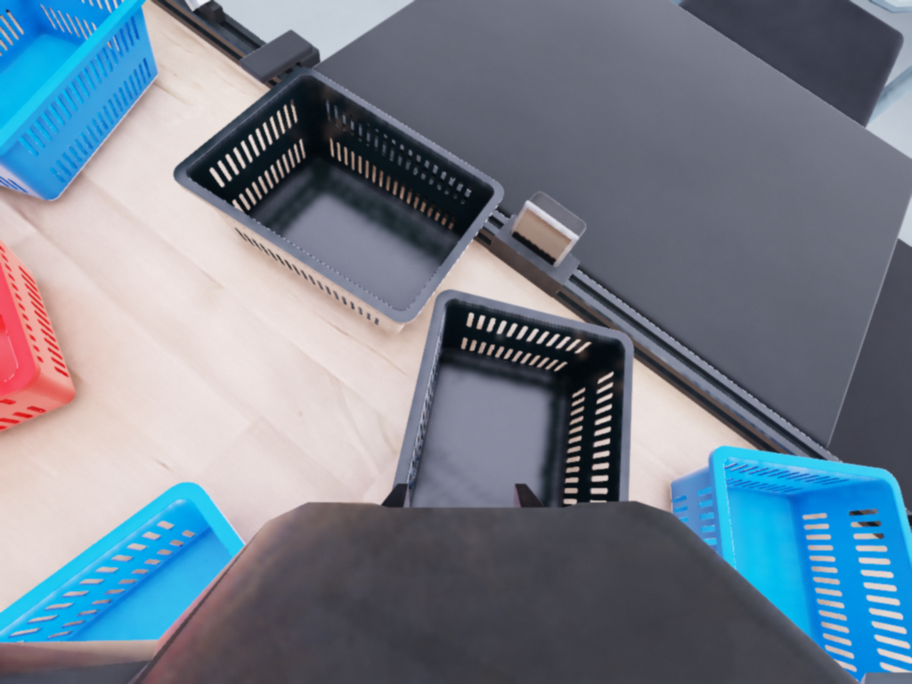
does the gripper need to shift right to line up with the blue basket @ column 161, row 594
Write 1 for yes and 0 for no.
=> 0
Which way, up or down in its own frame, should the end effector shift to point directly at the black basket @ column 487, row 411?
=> To aim directly at the black basket @ column 487, row 411, the end effector must shift, in its own frame, down.
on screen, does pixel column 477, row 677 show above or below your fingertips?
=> In the photo, pixel column 477, row 677 is below the fingertips.
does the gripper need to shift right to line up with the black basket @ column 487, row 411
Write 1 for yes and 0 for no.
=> 1
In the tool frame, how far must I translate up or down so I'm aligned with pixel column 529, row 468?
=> In gripper coordinates, the vertical correction needed to align with pixel column 529, row 468 is 0.076 m down.
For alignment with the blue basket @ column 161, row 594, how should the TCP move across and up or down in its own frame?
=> The sideways and vertical offset from the gripper's axis to the blue basket @ column 161, row 594 is 0.149 m left and 0.097 m down.
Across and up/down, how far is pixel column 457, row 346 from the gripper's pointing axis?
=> The sideways and vertical offset from the gripper's axis to pixel column 457, row 346 is 0.001 m left and 0.011 m down.
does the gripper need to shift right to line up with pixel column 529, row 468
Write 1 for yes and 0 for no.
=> 1
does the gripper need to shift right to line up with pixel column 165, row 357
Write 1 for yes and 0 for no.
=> 0
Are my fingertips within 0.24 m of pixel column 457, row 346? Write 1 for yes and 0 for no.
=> 1
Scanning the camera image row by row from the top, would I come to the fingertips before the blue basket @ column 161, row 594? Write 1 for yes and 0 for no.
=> 1.
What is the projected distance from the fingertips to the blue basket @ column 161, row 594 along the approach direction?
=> The axial distance from the jaws to the blue basket @ column 161, row 594 is 0.036 m.
